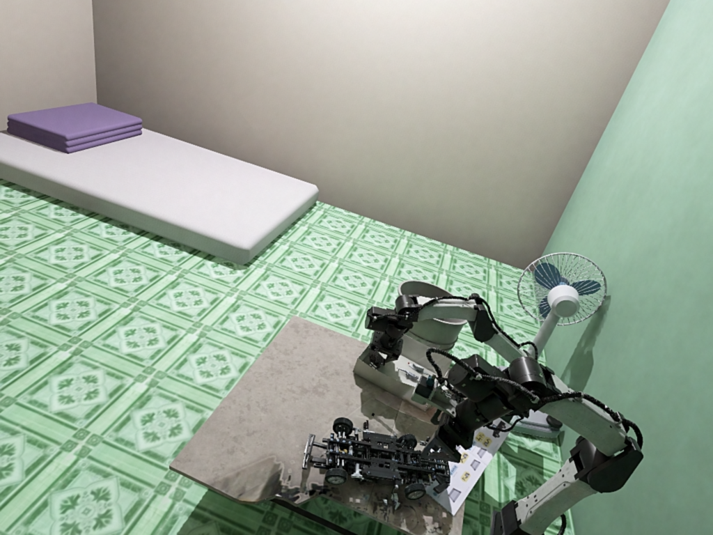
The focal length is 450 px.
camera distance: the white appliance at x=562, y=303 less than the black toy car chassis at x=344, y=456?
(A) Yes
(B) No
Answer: (B)
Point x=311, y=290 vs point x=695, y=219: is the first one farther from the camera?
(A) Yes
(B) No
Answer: (A)
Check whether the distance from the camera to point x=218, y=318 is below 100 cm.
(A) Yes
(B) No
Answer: (B)
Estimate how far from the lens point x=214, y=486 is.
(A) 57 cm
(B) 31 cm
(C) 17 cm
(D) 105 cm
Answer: (D)
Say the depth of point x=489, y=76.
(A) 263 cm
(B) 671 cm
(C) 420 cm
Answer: (A)
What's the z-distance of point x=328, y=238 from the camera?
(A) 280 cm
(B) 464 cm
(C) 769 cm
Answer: (A)
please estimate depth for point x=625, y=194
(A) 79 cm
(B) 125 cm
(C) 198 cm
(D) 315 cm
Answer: (C)
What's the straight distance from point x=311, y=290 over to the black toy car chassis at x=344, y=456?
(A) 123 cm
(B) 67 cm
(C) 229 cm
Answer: (A)
